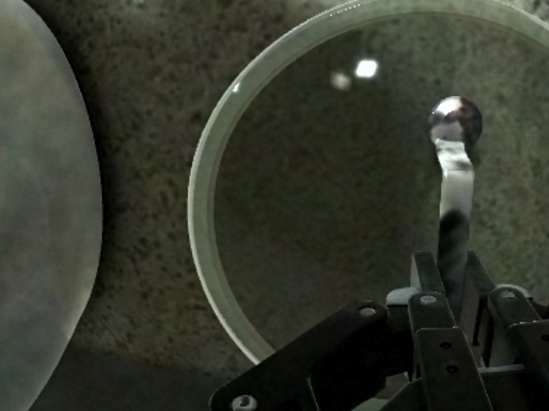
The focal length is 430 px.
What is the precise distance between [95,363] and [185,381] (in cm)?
6.4

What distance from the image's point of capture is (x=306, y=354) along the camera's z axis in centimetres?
9.9

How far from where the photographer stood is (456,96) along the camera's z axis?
5.79 inches

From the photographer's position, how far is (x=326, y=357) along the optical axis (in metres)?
0.099

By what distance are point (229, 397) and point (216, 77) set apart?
145 mm

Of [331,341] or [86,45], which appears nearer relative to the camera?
[331,341]

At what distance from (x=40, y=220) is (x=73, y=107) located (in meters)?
0.062

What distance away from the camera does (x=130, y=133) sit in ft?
0.679

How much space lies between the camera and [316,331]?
0.109 meters

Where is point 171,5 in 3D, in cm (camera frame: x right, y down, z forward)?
(-5.2, -9.2, 18.6)

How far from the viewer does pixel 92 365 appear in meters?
0.255

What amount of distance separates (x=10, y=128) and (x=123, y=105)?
78 mm

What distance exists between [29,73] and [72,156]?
1.57 inches

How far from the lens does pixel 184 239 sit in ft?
0.715

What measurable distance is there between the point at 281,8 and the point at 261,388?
0.505 ft

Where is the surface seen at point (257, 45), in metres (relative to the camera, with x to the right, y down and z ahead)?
(-0.010, -0.070, 0.184)

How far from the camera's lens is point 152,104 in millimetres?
201

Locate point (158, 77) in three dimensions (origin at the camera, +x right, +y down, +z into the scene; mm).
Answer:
(-57, -60, 197)

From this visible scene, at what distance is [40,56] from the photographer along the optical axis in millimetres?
161
